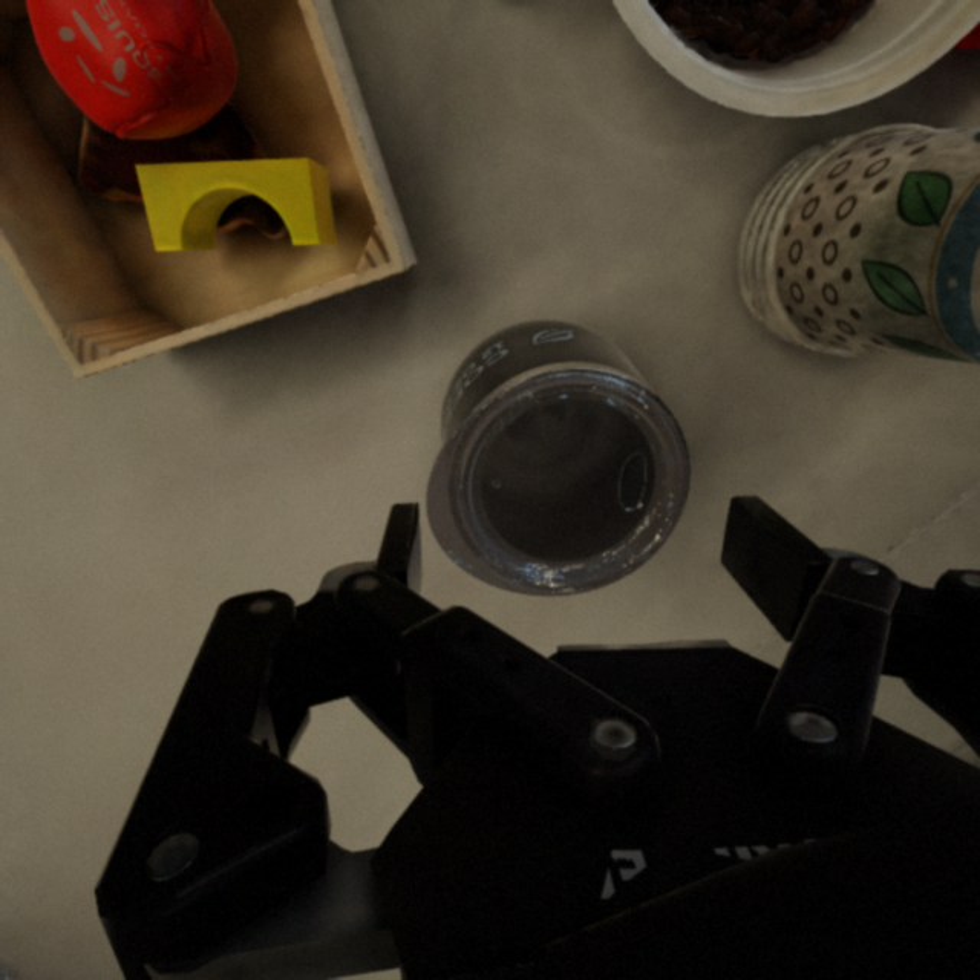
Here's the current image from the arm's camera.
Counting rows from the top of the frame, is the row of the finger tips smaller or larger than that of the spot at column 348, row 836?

Smaller

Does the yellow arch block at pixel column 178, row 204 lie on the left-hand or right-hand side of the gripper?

Left

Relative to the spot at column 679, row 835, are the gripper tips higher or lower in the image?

Higher

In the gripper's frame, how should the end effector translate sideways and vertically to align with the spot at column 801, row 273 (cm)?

Right: 10.3 cm; up: 6.2 cm

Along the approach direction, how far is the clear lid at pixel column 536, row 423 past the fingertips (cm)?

2.1 cm

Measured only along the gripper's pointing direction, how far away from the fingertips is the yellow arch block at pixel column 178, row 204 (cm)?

8.4 cm

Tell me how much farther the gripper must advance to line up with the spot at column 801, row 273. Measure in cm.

7.9 cm

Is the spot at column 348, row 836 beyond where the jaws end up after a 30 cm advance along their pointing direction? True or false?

False

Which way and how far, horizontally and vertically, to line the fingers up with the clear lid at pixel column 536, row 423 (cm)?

Left: 0.7 cm; up: 2.1 cm

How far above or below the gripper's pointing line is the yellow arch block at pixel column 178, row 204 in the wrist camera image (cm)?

Up: 8.6 cm

